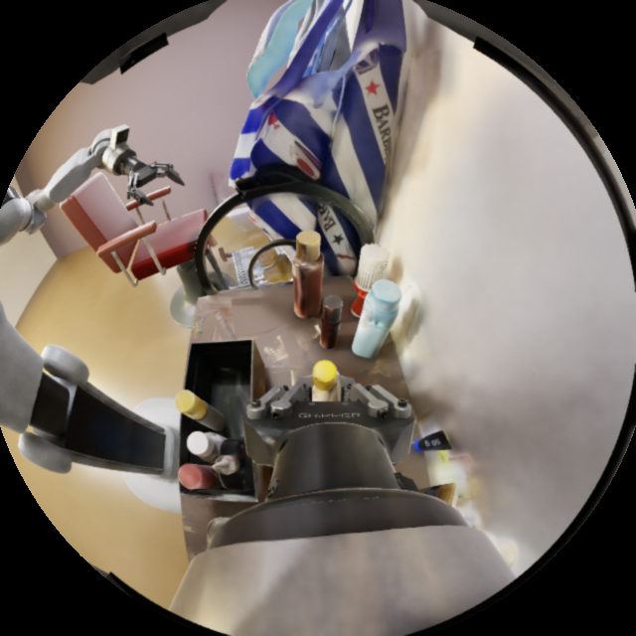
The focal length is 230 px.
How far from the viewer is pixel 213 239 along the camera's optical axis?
1387 millimetres

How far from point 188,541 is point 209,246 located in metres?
1.27

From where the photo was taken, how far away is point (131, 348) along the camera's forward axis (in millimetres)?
1328

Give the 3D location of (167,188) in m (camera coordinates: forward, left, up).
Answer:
(1.135, 0.994, 0.856)

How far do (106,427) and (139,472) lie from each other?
0.26 metres

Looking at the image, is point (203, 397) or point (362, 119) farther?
point (203, 397)

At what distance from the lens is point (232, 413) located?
34.5 centimetres

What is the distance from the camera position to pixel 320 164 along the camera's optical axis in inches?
12.77

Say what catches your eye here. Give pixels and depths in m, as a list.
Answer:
- light blue bottle (366, 336): 0.366 m
- reddish-brown bottle (304, 273): 0.375 m
- striped barber cape (339, 112): 0.242 m

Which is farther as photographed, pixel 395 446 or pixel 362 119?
pixel 362 119

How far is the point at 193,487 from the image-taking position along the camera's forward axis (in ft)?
0.58

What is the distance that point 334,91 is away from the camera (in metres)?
0.21

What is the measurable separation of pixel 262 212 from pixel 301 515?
45.0 centimetres

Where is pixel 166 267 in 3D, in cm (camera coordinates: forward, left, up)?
(110.6, 86.5, 28.6)

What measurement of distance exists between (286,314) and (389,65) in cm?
48.7

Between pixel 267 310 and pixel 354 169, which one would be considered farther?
pixel 267 310

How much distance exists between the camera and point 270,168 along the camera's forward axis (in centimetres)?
30.3

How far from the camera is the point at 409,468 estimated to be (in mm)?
294
